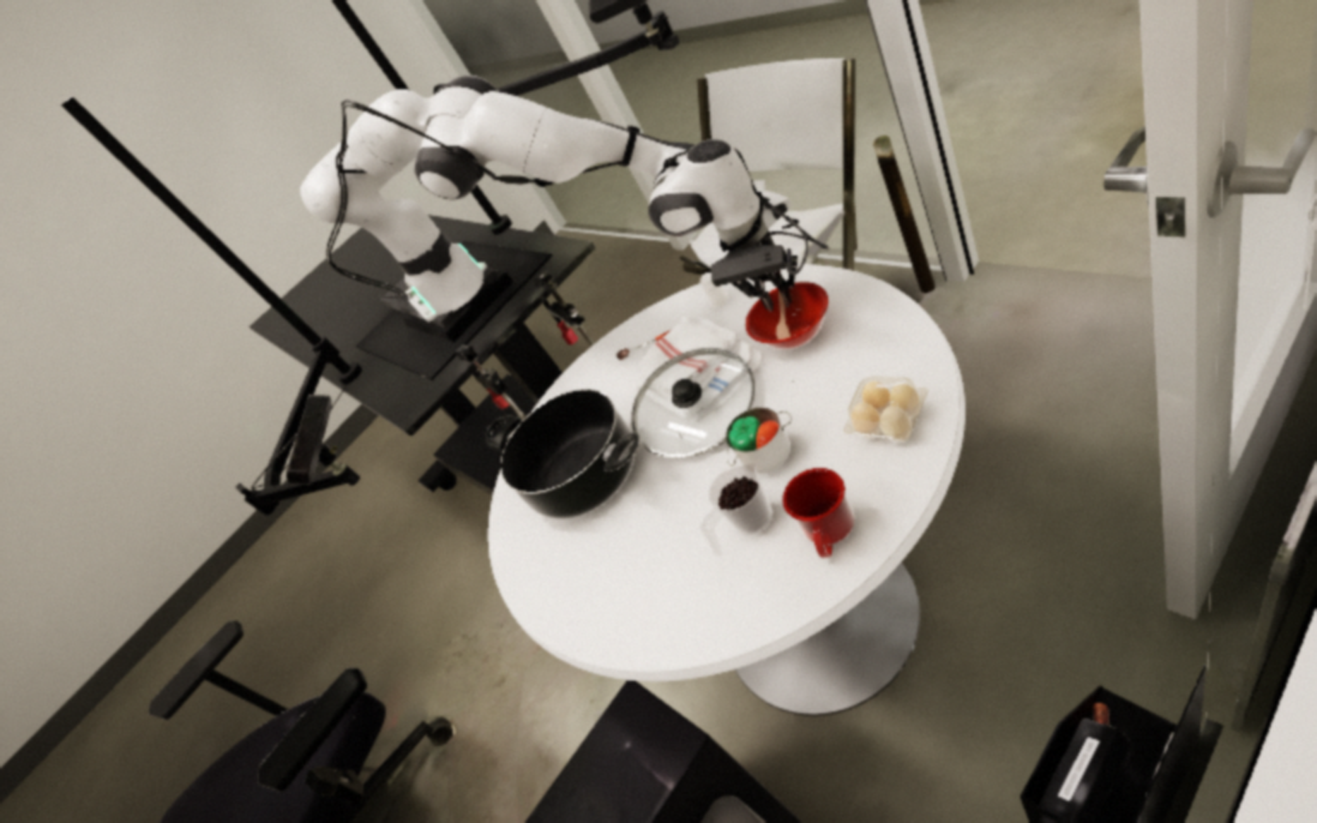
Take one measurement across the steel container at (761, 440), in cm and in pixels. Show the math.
Physical size ≈ 10.6 cm
Edges: (725, 438), (790, 442)
Size in pixels = sqrt((790 - 725)^2 + (442 - 438)^2) = 65 px
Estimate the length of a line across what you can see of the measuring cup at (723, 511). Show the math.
Physical size ≈ 11.0 cm
Edges: (699, 527), (762, 489)
Size in pixels = sqrt((762 - 699)^2 + (527 - 489)^2) = 74 px
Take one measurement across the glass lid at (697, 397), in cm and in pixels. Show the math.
Physical size ≈ 24.7 cm
Edges: (646, 449), (739, 356)
Size in pixels = sqrt((739 - 646)^2 + (449 - 356)^2) = 132 px
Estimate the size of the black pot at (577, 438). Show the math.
Physical size ≈ 25.2 cm
Edges: (506, 483), (627, 426)
Size in pixels = sqrt((627 - 506)^2 + (483 - 426)^2) = 134 px
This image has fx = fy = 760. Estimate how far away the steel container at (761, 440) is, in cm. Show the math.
Depth = focal length * physical size / size in pixels = 760 * 10.6 / 65 = 123.9 cm
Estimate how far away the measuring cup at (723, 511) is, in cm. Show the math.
Depth = focal length * physical size / size in pixels = 760 * 11.0 / 74 = 113.0 cm
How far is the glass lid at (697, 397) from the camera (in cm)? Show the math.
Depth = focal length * physical size / size in pixels = 760 * 24.7 / 132 = 142.2 cm
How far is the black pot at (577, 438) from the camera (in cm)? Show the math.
Depth = focal length * physical size / size in pixels = 760 * 25.2 / 134 = 142.9 cm
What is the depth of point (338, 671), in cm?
250.0
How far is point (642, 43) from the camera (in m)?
1.463
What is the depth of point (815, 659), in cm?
176.1
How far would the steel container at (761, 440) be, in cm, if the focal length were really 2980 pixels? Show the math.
Depth = focal length * physical size / size in pixels = 2980 * 10.6 / 65 = 486.0 cm
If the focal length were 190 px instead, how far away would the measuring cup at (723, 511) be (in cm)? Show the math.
Depth = focal length * physical size / size in pixels = 190 * 11.0 / 74 = 28.2 cm
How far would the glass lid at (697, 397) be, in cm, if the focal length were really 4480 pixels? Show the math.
Depth = focal length * physical size / size in pixels = 4480 * 24.7 / 132 = 838.3 cm
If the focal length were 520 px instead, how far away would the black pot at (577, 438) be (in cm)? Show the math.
Depth = focal length * physical size / size in pixels = 520 * 25.2 / 134 = 97.8 cm
